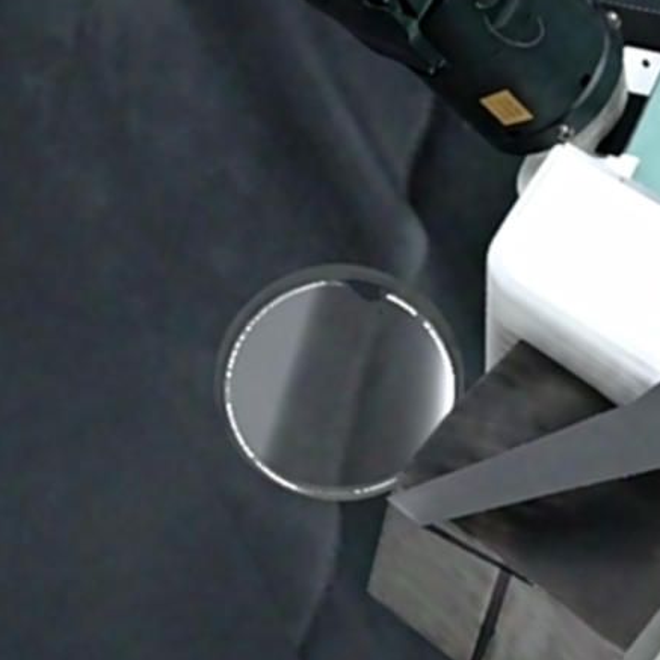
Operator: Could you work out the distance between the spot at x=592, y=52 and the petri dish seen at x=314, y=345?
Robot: It's about 311mm.
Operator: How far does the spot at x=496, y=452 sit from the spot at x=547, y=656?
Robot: I'd say 49mm.
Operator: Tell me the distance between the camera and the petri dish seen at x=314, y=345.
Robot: About 1658mm.
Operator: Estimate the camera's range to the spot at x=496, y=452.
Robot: The depth is 998mm.
